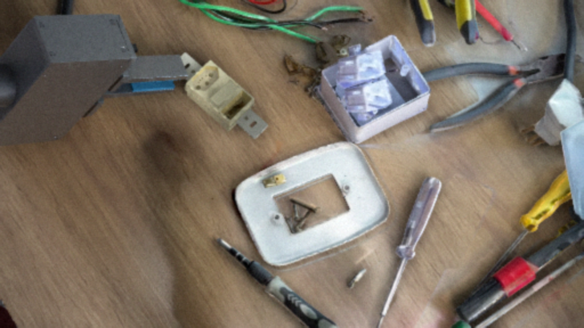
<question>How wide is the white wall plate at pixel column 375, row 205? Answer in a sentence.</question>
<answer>I'd put it at 12.9 centimeters.</answer>
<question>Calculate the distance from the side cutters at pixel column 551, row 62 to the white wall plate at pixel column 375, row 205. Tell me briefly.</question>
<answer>Straight line: 23.0 centimeters.</answer>
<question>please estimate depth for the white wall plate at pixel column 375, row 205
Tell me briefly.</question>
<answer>About 119.3 centimeters.</answer>
